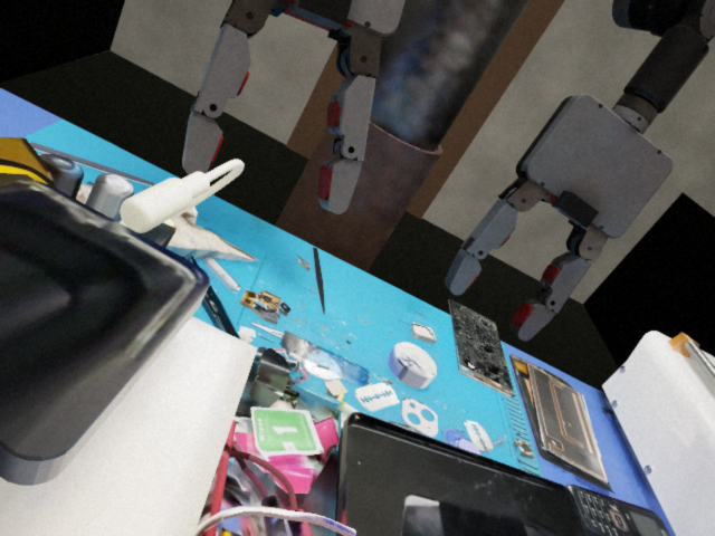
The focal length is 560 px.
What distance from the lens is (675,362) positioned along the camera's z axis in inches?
23.87

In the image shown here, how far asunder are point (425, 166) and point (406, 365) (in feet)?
1.061

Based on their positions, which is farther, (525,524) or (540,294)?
(540,294)

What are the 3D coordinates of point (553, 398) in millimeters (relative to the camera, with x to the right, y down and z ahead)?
(216, 144, 618)

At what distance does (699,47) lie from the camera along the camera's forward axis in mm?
614

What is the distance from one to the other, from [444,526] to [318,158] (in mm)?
527

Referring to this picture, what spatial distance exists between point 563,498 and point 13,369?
14.96 inches

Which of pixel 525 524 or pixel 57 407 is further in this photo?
pixel 525 524

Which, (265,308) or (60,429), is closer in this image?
(60,429)

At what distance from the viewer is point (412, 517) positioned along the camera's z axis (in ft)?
1.082

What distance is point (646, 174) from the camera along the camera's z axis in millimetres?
647

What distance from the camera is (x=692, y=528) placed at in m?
0.495

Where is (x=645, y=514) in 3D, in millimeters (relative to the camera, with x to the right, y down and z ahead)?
(259, 222, 505)

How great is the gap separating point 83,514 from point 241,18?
383 mm

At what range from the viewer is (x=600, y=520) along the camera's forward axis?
1.532ft

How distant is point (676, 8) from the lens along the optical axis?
0.634 meters

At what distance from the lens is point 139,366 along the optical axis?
0.183m
